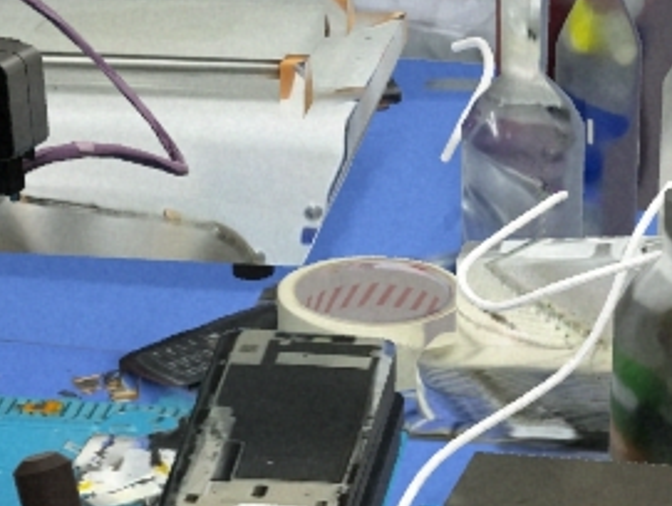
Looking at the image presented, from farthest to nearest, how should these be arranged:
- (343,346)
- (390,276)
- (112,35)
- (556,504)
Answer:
(112,35), (390,276), (343,346), (556,504)

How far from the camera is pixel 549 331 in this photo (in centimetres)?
96.8

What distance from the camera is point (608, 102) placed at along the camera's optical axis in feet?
3.643

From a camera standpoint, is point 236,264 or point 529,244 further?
point 236,264

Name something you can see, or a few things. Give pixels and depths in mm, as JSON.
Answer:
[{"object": "disassembled phone screen", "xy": [264, 390], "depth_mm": 887}]

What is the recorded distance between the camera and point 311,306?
3.416 ft

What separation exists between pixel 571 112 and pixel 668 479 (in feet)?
0.801

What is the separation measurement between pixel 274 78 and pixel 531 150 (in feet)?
0.441

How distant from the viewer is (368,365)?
2.964 feet

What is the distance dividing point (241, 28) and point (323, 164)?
0.120 meters

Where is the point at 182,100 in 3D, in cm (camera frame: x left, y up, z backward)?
(7.8, 7.7, -109.4)

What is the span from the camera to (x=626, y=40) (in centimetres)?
110.4

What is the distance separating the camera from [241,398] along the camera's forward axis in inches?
34.73

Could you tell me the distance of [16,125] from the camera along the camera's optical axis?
83.3 cm

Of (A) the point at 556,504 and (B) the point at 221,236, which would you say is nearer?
(A) the point at 556,504

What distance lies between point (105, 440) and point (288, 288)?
0.128 meters

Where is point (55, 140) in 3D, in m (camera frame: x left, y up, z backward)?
(0.141, 0.057, -1.085)

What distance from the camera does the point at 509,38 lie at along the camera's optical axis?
40.83 inches
